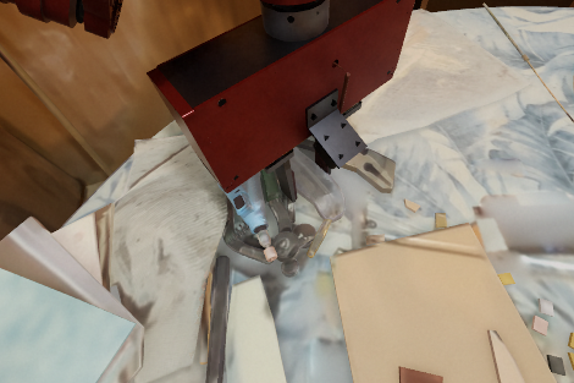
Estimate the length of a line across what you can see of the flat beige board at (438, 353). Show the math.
Actual span ≈ 14.0 cm
Edges: (350, 370), (531, 336)
Span in the image = sqrt((531 - 350)^2 + (370 - 336)^2) = 184 px
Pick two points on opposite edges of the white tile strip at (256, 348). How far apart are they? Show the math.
Actual span ≈ 4.2 cm
Edges: (225, 355), (278, 344)
Span in the image = sqrt((278 - 225)^2 + (355 - 344)^2) = 54 px
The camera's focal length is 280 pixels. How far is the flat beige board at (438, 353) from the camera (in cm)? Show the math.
Depth = focal length * actual span / span in the image = 280 * 14.0 / 184 = 21.3 cm
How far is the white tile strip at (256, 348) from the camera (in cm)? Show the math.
Depth = focal length * actual span / span in the image = 280 * 4.2 / 54 = 21.8 cm
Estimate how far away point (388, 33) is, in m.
0.186
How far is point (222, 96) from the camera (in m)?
0.129
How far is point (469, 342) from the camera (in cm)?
21.6
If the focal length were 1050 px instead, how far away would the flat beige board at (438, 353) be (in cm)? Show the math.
Depth = focal length * actual span / span in the image = 1050 * 14.0 / 184 = 79.9 cm
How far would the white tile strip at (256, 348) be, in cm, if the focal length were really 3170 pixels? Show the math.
Depth = focal length * actual span / span in the image = 3170 * 4.2 / 54 = 246.6 cm
